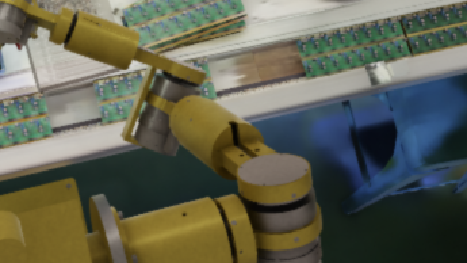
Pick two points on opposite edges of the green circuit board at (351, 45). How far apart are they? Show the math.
Real size ≈ 9.3 cm
Opposite edges: (348, 27), (357, 69)
Apparent size = sqrt((357 - 348)^2 + (69 - 27)^2) = 43 px
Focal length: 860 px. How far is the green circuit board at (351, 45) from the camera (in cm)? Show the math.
Distance = focal length * real size / apparent size = 860 * 9.3 / 43 = 186.0 cm
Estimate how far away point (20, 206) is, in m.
2.11
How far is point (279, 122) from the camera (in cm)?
255.5
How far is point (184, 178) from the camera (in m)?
2.46
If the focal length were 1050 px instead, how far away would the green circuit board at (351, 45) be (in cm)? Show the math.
Distance = focal length * real size / apparent size = 1050 * 9.3 / 43 = 227.1 cm
